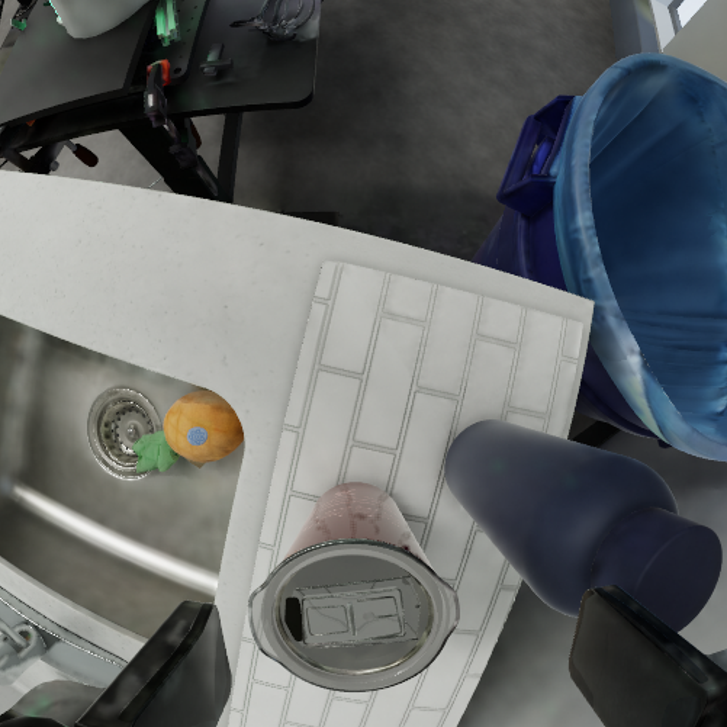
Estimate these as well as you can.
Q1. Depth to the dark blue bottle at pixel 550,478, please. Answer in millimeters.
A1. About 160 millimeters from the camera.

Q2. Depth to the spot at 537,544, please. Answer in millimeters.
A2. About 143 millimeters from the camera.

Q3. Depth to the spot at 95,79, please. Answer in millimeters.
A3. About 359 millimeters from the camera.

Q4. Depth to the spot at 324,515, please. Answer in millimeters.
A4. About 228 millimeters from the camera.

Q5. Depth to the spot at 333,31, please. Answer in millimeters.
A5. About 1227 millimeters from the camera.

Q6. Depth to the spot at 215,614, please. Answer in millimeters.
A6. About 63 millimeters from the camera.

